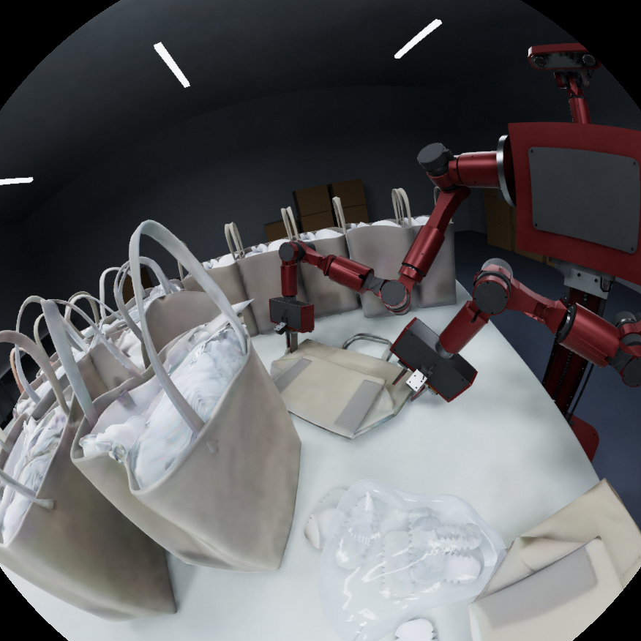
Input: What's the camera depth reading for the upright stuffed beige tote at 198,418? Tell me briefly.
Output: Around 20.0 centimetres.
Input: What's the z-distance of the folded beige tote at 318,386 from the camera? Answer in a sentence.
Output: I'd say 62.5 centimetres.
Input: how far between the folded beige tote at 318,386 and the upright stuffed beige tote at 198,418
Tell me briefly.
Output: Looks like 44.3 centimetres.
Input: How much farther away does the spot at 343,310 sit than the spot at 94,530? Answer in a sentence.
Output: The spot at 343,310 is farther by 84.7 centimetres.
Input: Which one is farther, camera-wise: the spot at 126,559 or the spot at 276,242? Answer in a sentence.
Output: The spot at 276,242 is farther.
